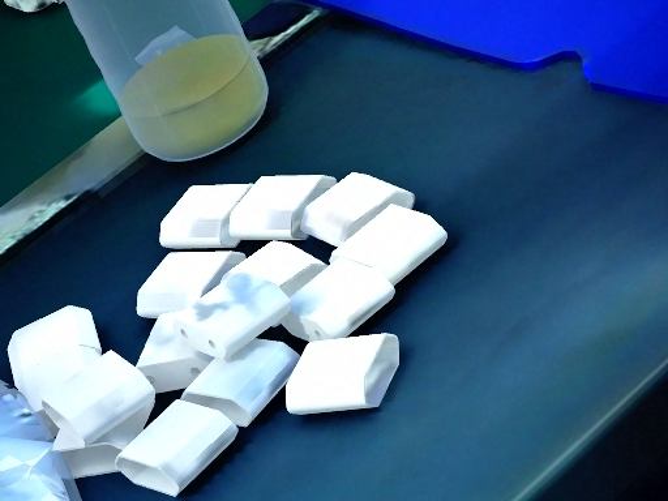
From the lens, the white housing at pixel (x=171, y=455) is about 91.3 centimeters away.
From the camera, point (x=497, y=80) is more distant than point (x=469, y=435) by 19.1 centimeters.
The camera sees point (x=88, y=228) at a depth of 110.4 centimeters.
